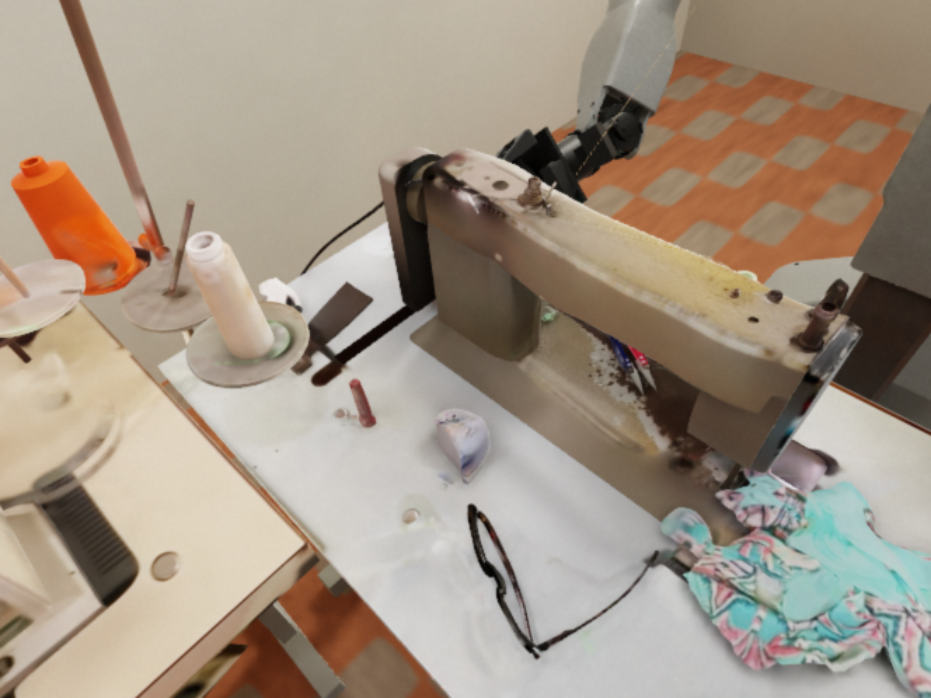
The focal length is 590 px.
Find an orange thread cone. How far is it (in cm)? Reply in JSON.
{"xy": [76, 230], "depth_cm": 61.3}
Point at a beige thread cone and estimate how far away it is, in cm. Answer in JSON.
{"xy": [236, 296], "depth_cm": 47.3}
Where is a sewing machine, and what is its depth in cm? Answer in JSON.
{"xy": [689, 438], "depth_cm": 64.4}
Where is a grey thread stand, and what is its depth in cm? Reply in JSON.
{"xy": [173, 288], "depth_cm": 57.9}
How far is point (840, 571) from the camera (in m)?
0.519
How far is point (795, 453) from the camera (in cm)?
62.2
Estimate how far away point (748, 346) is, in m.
0.441
